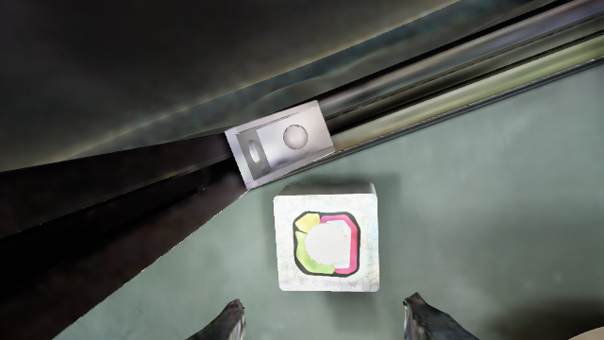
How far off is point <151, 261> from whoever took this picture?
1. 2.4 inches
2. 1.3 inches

1.

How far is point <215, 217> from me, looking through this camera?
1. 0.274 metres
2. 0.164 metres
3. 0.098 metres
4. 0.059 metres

2.

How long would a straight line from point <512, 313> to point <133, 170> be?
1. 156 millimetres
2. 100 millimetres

1.

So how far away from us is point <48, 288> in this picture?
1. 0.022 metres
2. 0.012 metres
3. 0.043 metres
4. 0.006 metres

3.

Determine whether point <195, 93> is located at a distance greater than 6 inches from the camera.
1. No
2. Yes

1.

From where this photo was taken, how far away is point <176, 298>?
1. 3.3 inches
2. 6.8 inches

2.

